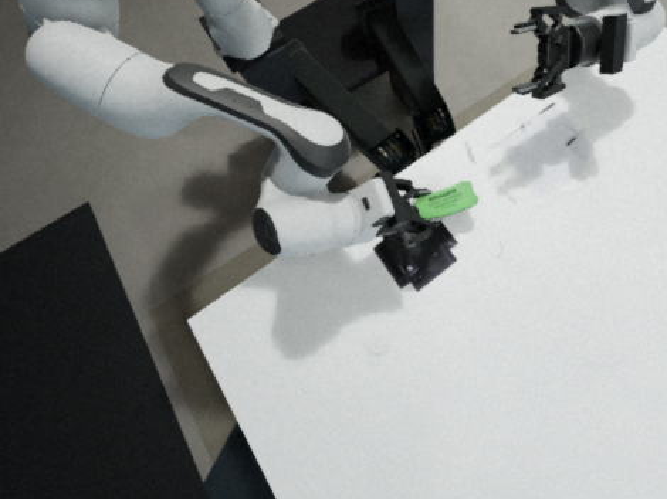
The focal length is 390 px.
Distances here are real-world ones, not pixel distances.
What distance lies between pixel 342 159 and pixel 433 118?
0.642m

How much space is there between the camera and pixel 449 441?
0.740 meters

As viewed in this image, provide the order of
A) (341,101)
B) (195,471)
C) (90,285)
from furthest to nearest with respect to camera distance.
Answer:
(90,285) → (195,471) → (341,101)

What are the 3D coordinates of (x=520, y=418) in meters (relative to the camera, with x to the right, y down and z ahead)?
(0.348, 0.304, 0.714)

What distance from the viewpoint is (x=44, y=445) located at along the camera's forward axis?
69.89 inches

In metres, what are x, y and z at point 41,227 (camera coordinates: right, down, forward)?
(-1.217, -0.127, 1.998)

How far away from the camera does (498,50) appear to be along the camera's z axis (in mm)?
1621

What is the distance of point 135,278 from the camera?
1.835 m

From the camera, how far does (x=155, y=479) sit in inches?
64.75

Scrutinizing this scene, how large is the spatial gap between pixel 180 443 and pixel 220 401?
0.179 m

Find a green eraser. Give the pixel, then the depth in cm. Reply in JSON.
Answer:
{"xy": [451, 194], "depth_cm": 74.0}

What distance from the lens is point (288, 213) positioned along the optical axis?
568 mm

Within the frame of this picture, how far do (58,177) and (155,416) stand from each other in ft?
3.799

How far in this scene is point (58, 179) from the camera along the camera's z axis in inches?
80.10

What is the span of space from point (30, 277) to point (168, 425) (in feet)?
2.899

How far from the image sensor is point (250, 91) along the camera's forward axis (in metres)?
0.548

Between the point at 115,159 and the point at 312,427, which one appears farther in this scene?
the point at 115,159

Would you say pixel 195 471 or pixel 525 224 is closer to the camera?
pixel 525 224
